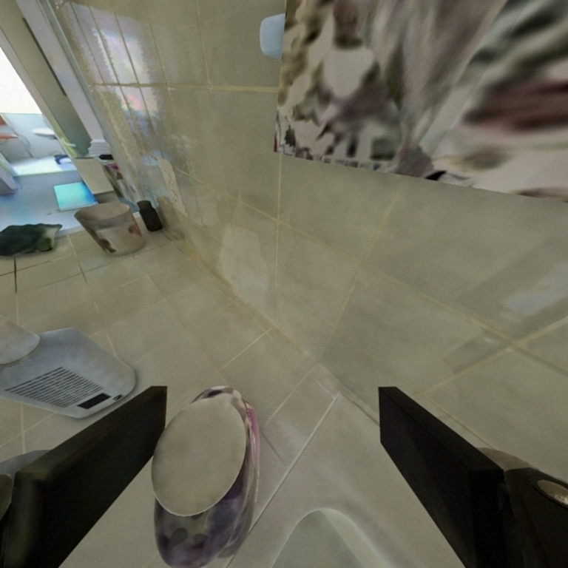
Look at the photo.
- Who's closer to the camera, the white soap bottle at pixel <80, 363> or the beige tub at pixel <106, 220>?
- the white soap bottle
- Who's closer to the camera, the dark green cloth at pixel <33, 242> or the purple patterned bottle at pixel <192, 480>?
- the purple patterned bottle
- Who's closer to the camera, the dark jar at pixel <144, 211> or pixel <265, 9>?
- pixel <265, 9>
